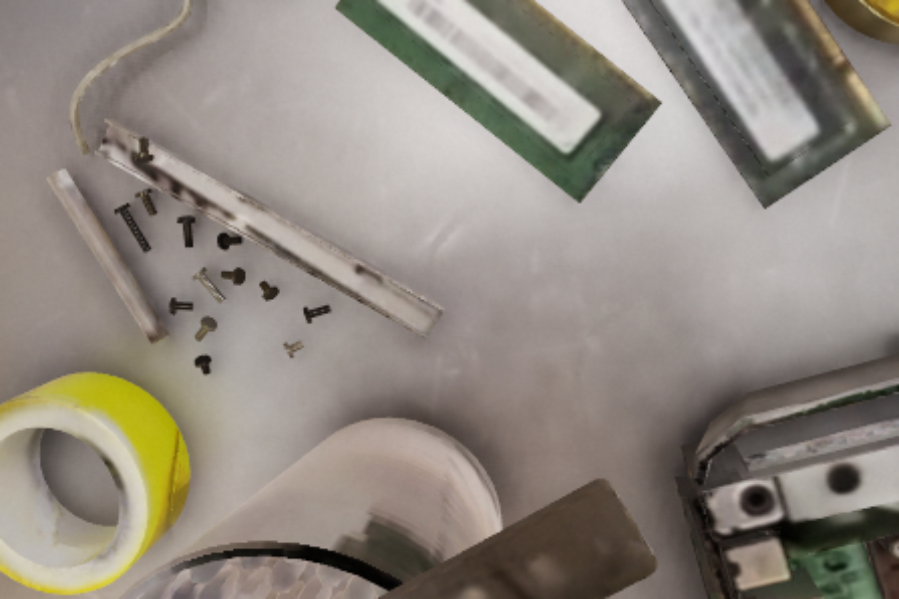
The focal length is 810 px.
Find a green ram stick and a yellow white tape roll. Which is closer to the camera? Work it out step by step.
Green ram stick: pixel (467, 63), depth ~ 17.4 cm
Yellow white tape roll: pixel (11, 489), depth ~ 19.9 cm
Comparison: 17.4 < 19.9
Closer to the camera: green ram stick
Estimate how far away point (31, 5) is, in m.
0.19
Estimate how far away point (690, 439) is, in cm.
18.5
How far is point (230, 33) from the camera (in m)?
0.18
